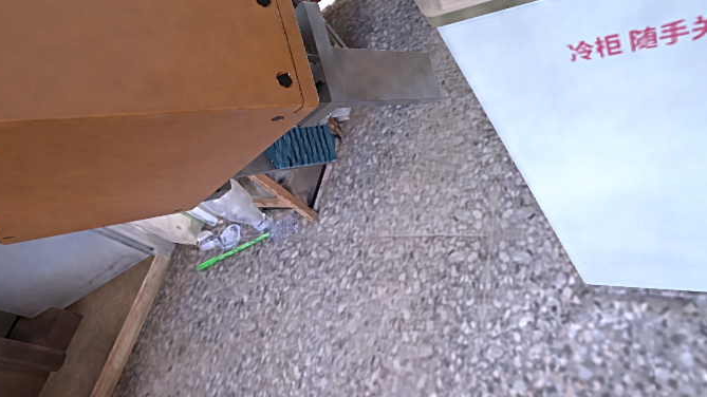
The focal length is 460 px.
Operator: Of the spot at pixel 556,268 and the spot at pixel 370,61, which sits deeper in the scene?
Robot: The spot at pixel 556,268.
Operator: Taking the spot at pixel 180,116 as the closer one, how much farther is the spot at pixel 421,156?
Robot: Around 1255mm deeper.
Operator: The spot at pixel 651,265 vs the spot at pixel 596,13: is the first one farther from the camera?
Robot: yep
Operator: From the spot at pixel 596,13, how far is the spot at pixel 370,61?
Robot: About 258mm, straight-line.
Operator: Distance of the spot at pixel 385,121 from the lens?
Robot: 1539mm, roughly.
Operator: How far is the spot at pixel 421,156 located from the spot at pixel 651,265?
Robot: 733mm
